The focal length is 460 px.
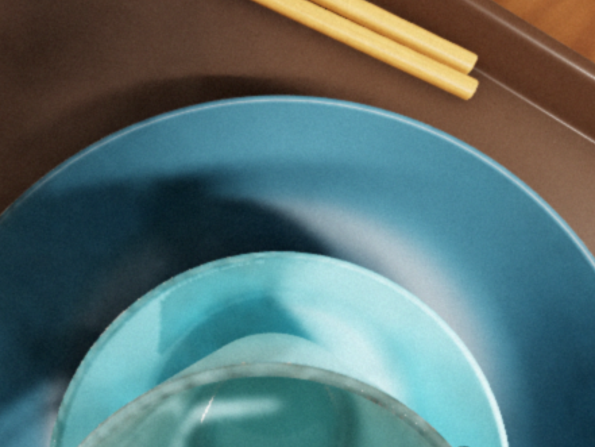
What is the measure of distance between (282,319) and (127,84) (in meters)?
0.103

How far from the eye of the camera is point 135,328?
0.412 ft

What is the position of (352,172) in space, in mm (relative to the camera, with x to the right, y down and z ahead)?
(18, -16, 152)

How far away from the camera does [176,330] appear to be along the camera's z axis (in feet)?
0.494

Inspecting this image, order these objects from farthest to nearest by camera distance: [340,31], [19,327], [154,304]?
[340,31] → [19,327] → [154,304]

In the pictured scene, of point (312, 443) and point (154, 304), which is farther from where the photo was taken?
point (312, 443)

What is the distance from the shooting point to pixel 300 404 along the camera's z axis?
14.9cm

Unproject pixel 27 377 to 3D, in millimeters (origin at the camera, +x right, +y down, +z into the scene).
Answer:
(-90, 51, 150)

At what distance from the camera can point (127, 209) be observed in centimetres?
15.0

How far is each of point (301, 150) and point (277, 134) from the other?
0.011m

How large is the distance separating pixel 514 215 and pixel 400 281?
1.92 inches

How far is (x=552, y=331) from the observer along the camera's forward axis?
0.470 ft

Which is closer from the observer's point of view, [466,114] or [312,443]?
[312,443]

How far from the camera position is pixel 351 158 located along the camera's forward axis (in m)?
0.146

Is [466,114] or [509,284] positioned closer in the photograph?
[509,284]

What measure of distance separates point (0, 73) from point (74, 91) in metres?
0.028

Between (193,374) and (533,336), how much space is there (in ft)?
0.409

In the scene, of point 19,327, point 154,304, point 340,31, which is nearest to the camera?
point 154,304

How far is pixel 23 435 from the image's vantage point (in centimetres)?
14.9

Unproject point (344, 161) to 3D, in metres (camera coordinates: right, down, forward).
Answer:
(0.015, -0.019, 0.148)

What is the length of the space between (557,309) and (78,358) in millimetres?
158

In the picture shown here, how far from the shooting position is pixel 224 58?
0.174 metres

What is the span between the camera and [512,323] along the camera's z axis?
156mm
